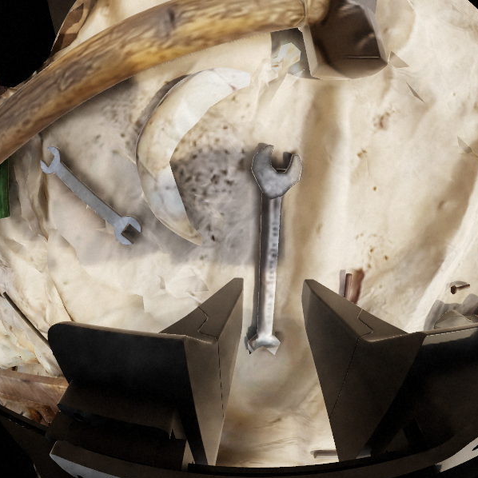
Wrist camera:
Input: distance left right from fingers to the small wrench at (x=116, y=221) (inches)? Digits only. Count left as positive.
Output: 3.4
Input: distance left right from fingers to the off-white curved crescent at (x=188, y=104) (inches)? Digits only. Use signs: + is left.
Output: 1.5
Input: distance left right from fingers to the surface at (x=101, y=67) (inches)? Digits only. Count left as positive.
Output: 3.3
Input: distance left right from fingers to the surface at (x=434, y=273) (inches)? Digits only. Count left as positive.
Output: -4.1
Input: distance left right from fingers to the green-handled screwdriver at (x=0, y=203) (inches)? Digits only. Count left as positive.
Output: 7.9
Input: distance left right from fingers to the hammer at (x=153, y=36) (inches)? Digits only. Count left as positive.
Output: 2.2
Input: In this wrist-cam shot, should you move up or down to point straight at the green-handled screwdriver at (x=0, y=203)?
Output: up
